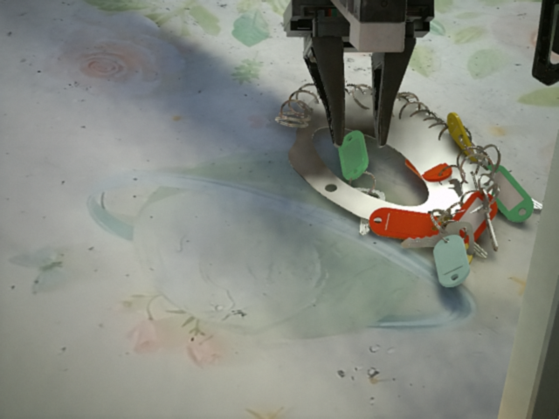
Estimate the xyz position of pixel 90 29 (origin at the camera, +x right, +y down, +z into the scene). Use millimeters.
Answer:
(-152, -145, 1228)

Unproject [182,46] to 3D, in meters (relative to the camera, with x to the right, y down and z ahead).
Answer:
(-0.077, -0.129, 1.216)

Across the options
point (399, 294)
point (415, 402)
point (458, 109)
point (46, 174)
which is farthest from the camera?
point (458, 109)

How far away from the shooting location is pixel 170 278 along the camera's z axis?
3.301 ft

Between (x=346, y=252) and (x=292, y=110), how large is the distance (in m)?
0.158

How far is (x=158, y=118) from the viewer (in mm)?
1141

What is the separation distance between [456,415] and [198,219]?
23.7 centimetres

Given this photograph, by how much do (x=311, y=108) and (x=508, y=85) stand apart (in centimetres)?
16.2

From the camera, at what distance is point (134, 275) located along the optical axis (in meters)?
1.007

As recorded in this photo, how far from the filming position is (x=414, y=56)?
4.020 feet

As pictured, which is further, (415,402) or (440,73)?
(440,73)

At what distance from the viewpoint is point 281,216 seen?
1062mm

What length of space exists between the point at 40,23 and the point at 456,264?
422 millimetres

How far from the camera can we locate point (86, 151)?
1.105 meters

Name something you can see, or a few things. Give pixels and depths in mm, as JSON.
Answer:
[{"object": "silver metal key holder", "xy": [431, 154], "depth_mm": 1104}]

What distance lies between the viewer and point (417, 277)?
40.23 inches

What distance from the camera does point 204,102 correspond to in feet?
3.805

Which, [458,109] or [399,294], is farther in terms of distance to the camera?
[458,109]
